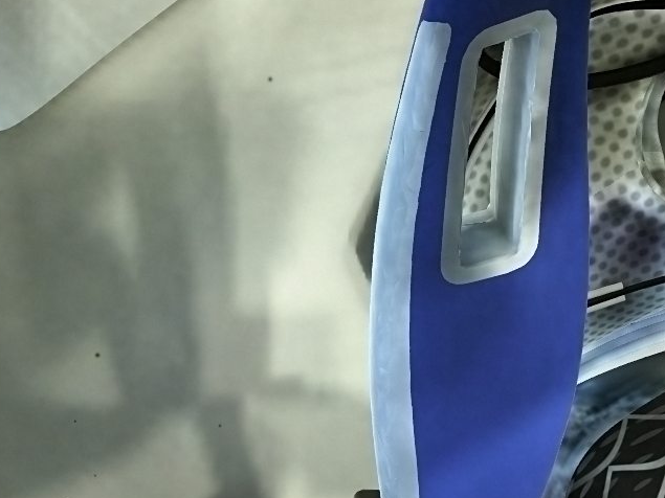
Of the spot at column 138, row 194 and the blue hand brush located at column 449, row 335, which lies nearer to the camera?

the blue hand brush located at column 449, row 335

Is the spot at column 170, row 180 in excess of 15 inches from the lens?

no

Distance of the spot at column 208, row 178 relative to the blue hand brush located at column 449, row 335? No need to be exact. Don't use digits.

seven inches

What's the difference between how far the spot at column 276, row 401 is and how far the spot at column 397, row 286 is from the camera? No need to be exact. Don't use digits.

seven inches

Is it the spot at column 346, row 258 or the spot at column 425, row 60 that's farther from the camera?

the spot at column 346, row 258

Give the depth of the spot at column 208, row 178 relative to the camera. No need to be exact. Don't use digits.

eleven inches

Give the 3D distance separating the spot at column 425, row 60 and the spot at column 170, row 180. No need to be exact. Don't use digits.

seven inches

